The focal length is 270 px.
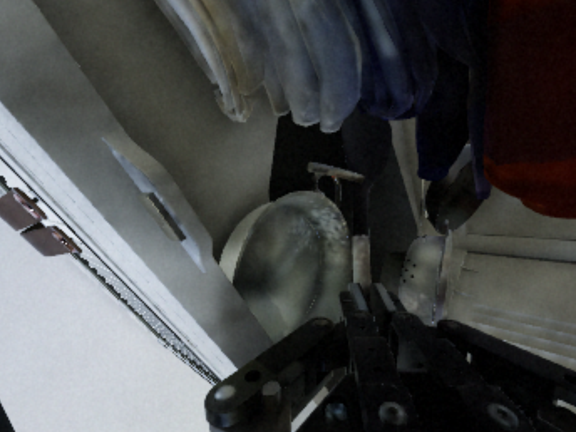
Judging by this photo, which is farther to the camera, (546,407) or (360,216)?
(360,216)

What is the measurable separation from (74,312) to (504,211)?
49.0cm

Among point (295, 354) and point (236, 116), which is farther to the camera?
point (236, 116)

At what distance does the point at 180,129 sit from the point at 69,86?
56 mm

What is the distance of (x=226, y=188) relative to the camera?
5.46 inches

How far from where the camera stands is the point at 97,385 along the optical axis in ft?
1.10

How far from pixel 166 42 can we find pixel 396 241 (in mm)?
257

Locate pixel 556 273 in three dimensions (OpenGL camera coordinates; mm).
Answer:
(269, -58, -241)

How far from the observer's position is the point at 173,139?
121mm

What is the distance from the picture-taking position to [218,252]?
0.14 metres

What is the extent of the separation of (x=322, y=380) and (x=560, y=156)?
0.361 feet

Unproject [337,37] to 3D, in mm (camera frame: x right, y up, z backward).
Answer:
(16, 53, -83)

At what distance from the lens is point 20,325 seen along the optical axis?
29.3 centimetres

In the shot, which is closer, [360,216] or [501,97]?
[501,97]

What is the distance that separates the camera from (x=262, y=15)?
0.293ft

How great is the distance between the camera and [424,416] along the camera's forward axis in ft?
0.21

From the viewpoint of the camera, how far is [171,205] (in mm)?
72
